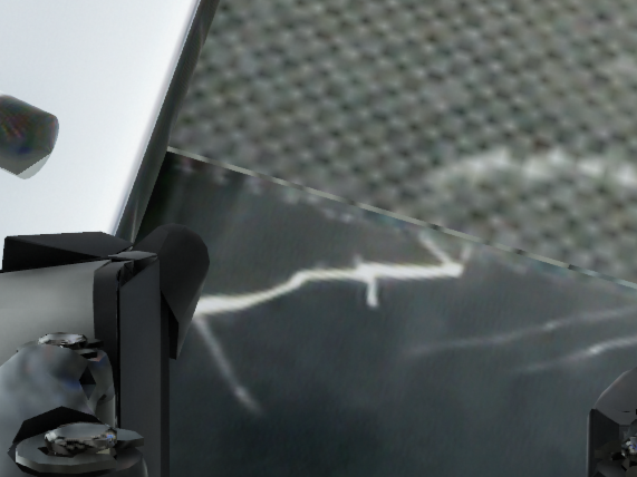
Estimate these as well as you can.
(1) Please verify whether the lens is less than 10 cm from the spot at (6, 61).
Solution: no
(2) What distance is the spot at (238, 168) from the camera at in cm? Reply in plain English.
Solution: Approximately 25.4 cm.
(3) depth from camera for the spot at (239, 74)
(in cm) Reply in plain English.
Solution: Looks like 26.1 cm.
